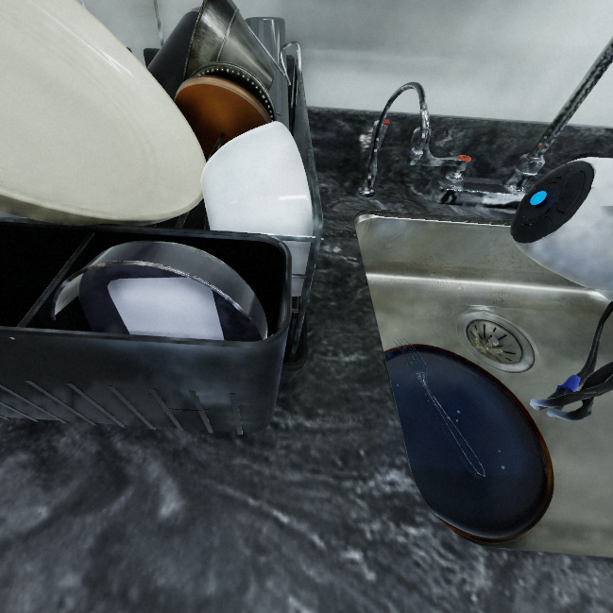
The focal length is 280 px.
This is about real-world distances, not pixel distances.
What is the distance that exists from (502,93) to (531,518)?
0.558m

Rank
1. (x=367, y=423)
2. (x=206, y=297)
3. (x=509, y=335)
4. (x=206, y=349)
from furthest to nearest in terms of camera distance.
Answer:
(x=509, y=335)
(x=367, y=423)
(x=206, y=297)
(x=206, y=349)

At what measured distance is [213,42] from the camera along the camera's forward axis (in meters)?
0.220

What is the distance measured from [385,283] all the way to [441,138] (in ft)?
0.852

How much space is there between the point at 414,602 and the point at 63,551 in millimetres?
212

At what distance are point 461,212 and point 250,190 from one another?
1.465 ft

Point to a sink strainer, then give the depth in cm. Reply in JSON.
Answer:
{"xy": [498, 338], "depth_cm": 54.9}

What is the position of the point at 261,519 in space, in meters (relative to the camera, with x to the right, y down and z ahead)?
(-0.035, 0.139, 0.195)

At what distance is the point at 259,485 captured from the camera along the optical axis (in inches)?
8.10

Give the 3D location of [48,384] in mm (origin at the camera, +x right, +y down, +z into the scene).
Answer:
(-121, 35, 116)

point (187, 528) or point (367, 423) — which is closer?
point (187, 528)

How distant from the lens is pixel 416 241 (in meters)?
0.506

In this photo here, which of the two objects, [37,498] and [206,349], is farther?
[37,498]

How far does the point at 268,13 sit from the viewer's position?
0.345 m

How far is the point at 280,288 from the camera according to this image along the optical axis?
0.467 feet

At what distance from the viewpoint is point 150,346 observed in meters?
0.091

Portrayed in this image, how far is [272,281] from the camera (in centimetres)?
14.8

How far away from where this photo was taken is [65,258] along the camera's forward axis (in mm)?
130
